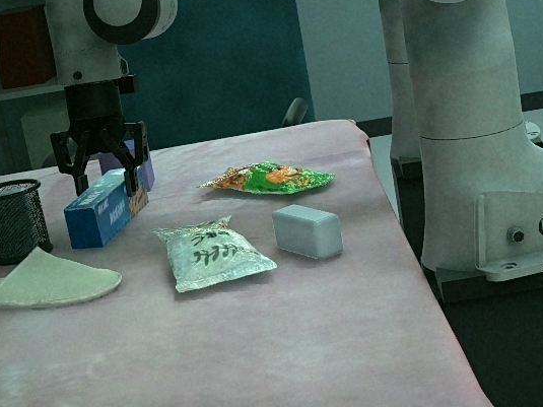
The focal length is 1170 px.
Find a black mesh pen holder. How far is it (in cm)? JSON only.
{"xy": [1, 262], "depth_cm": 154.4}
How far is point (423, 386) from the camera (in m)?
0.99
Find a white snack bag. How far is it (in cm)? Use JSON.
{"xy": [217, 252], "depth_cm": 134.8}
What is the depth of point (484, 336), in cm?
120.3
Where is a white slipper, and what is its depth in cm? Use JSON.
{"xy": [58, 286], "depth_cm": 136.3}
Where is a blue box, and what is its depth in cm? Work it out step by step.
Location: (108, 213)
Endpoints: (88, 187), (123, 227)
Size in the image = sqrt((123 - 88)^2 + (227 - 187)^2) = 53 px
Physical size: about 7.6 cm
Depth = focal length * physical size / size in the image = 1170 * 7.6 / 53 = 167.8 cm
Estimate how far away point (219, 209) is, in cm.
165.1
